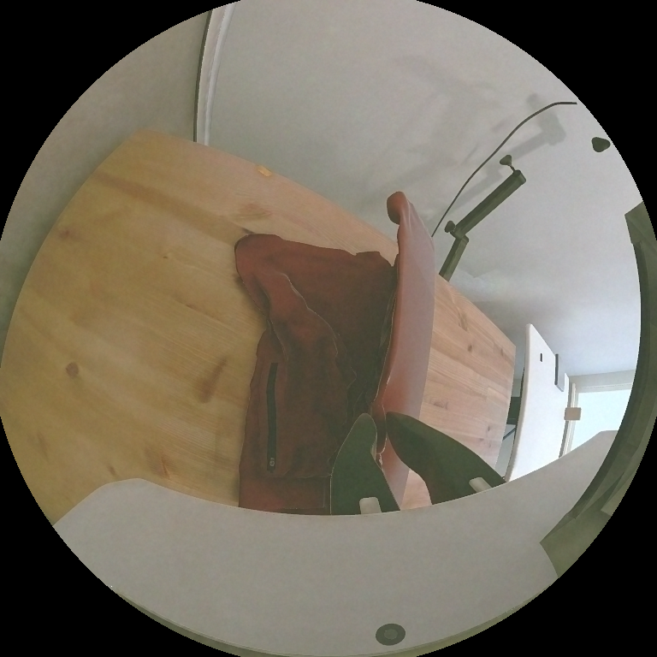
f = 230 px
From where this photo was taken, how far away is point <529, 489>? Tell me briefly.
The image puts point <529, 489> at a depth of 3.6 centimeters.
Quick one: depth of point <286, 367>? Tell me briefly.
The distance between the lens and point <286, 367> is 27.6 centimeters.
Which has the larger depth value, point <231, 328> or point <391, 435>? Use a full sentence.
Out of point <231, 328> and point <391, 435>, the one further from the camera is point <231, 328>.
